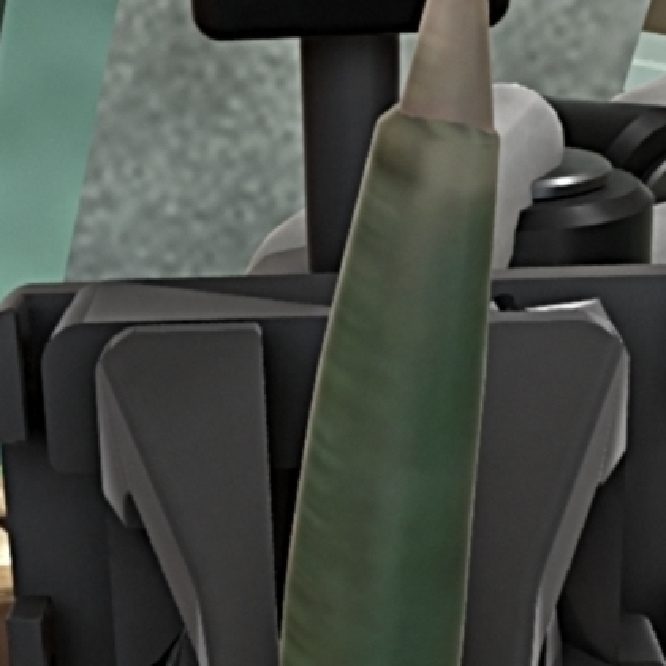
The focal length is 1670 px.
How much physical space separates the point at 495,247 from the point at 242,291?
0.080 m

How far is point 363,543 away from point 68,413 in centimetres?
8.4

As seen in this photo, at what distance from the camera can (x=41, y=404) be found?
23.3 cm

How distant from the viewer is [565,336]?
7.86 inches

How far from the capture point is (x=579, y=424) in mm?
187

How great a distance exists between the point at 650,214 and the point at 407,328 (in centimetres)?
19.9

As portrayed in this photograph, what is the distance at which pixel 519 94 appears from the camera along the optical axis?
32.0cm

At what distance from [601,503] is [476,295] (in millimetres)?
85

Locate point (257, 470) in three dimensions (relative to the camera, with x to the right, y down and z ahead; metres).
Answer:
(-0.008, 0.015, 0.182)

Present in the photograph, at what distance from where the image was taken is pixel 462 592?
138 mm

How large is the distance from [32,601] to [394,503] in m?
0.119

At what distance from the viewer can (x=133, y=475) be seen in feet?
0.626

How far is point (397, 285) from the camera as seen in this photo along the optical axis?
129 mm

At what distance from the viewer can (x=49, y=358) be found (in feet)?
0.684

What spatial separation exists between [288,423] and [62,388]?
2.9 cm

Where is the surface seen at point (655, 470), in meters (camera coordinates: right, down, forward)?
(0.045, 0.019, 0.236)

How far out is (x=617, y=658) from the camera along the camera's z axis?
0.704 ft

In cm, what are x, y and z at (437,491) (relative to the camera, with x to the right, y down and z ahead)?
(0.8, 1.3, 13.4)
